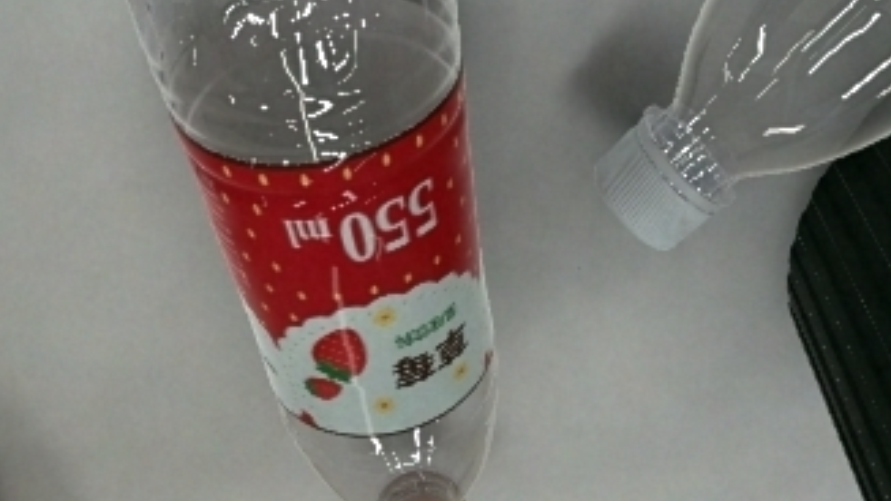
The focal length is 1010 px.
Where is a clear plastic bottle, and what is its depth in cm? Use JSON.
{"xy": [341, 268], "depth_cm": 22.0}
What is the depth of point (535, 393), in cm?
37.0
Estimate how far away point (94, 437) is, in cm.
34.2
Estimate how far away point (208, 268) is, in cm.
29.6
